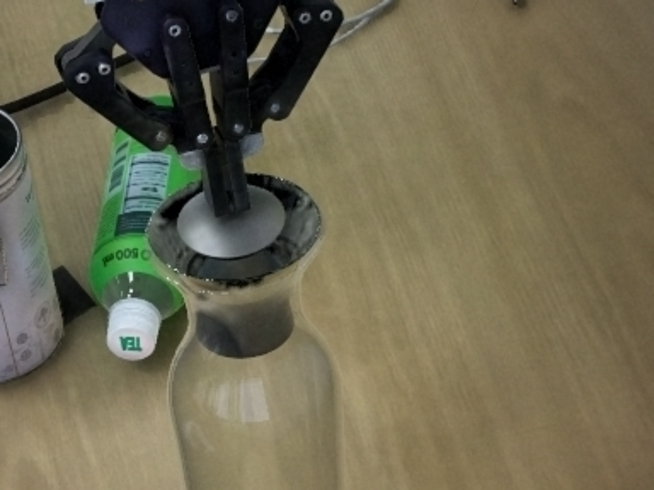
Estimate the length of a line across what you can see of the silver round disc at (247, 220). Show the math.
Actual size ~ 5.0 cm
Opposite edges: (179, 231), (285, 215)
Apparent size = sqrt((285 - 179)**2 + (231 - 215)**2) = 107 px
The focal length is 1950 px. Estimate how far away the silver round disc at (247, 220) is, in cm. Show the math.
Distance from the camera = focal length * actual size / apparent size = 1950 * 5.0 / 107 = 91.1 cm
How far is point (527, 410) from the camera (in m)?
1.147
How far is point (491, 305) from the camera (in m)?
1.218
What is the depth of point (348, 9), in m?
1.479
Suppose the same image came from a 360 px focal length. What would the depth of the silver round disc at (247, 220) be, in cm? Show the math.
Distance from the camera = focal length * actual size / apparent size = 360 * 5.0 / 107 = 16.8 cm
